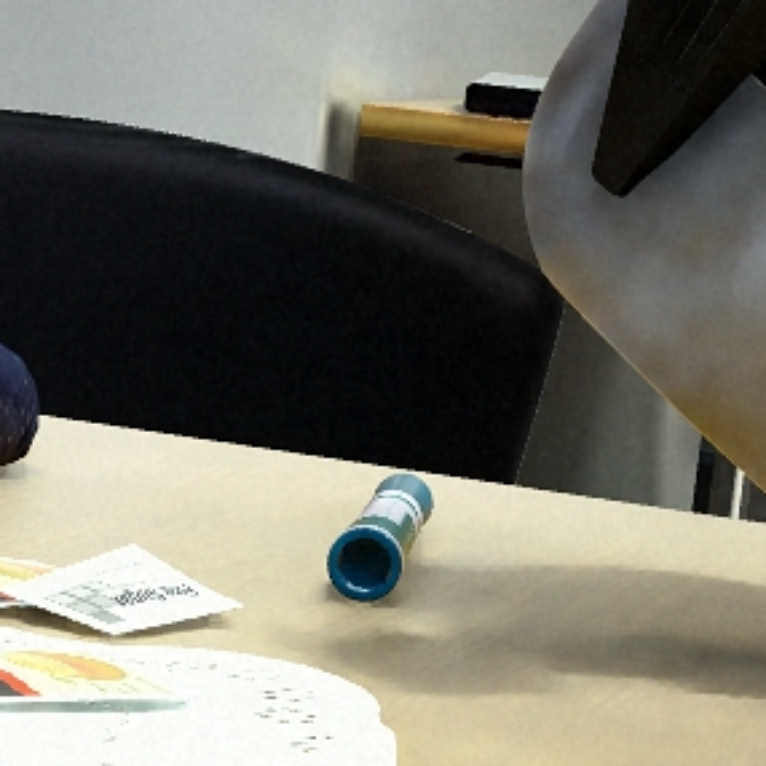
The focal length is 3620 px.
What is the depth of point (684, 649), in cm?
93.8
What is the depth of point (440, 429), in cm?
159.3
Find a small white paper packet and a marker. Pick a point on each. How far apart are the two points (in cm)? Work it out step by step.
Small white paper packet: at (87, 598), depth ≈ 88.4 cm
Marker: at (370, 553), depth ≈ 95.5 cm
Offset in the image plane ≈ 7.5 cm
Depth offset = 95.5 - 88.4 = 7.1 cm
Total distance = sqrt(offset in the image plane^2 + depth offset^2) = sqrt(7.5^2 + 7.1^2) = 10.3 cm
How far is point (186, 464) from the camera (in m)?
1.18
